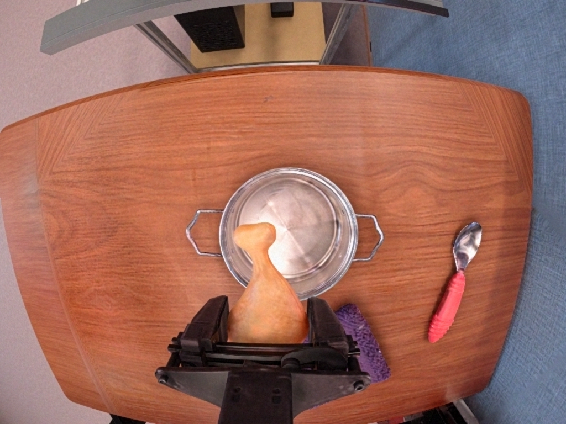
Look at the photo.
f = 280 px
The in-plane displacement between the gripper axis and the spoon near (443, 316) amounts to 7 inches right and 2 inches down.
